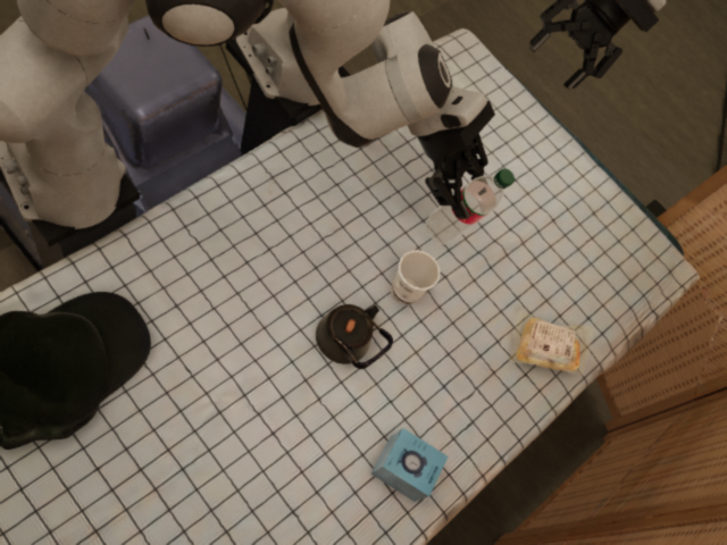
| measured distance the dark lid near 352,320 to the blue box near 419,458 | 24.4 cm |
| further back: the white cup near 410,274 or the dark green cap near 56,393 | the white cup |
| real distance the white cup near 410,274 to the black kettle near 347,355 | 22.1 cm |
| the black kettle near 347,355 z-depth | 115.2 cm |
